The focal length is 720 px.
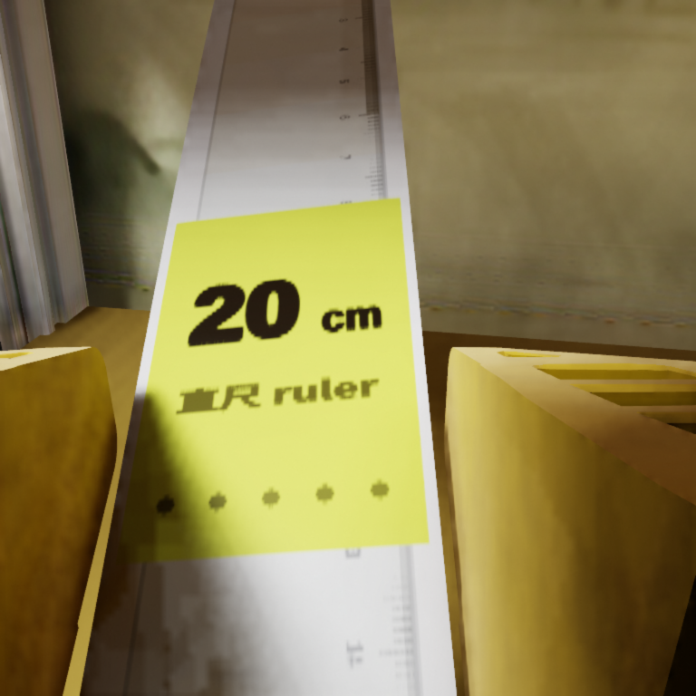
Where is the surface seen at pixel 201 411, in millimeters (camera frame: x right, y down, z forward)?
(-17, 7, 84)

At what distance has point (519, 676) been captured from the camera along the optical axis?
0.141ft

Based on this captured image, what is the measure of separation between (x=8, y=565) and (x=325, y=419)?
0.116 feet

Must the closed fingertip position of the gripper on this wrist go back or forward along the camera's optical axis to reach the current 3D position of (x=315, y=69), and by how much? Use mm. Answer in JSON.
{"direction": "forward", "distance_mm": 40}

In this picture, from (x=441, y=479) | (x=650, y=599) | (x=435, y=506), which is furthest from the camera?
(x=441, y=479)

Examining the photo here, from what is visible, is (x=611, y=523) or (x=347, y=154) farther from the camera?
(x=347, y=154)

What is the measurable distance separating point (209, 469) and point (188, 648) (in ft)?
0.06

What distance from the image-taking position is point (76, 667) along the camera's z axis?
162 millimetres

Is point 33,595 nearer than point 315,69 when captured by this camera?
Yes

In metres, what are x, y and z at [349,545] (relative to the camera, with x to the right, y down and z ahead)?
(0.000, 0.020, 0.072)

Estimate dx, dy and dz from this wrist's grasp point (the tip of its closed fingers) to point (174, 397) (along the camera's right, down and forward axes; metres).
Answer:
(-0.013, 0.001, 0.003)

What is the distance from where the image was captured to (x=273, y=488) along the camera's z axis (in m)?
0.08

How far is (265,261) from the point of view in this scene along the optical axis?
97mm

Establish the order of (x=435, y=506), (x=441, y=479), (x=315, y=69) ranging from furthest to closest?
(x=441, y=479) > (x=315, y=69) > (x=435, y=506)

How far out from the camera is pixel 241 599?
70 millimetres

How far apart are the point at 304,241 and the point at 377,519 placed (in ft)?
0.14

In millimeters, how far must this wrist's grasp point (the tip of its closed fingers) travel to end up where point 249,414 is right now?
5

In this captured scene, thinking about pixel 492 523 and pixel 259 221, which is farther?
pixel 259 221

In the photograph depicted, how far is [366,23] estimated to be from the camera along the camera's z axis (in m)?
0.13

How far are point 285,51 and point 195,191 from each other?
0.124 ft

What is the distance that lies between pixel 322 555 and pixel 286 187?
0.06 m

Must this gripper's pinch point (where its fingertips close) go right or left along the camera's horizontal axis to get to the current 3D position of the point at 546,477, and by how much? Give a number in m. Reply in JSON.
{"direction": "right", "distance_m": 0.018}

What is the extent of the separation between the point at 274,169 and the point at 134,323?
0.26 metres

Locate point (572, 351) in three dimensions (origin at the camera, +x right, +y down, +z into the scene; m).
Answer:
(0.104, 0.001, 0.333)

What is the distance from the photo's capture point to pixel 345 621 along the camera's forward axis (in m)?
0.07

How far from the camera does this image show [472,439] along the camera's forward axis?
0.06 metres

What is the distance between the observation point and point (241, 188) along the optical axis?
0.11m
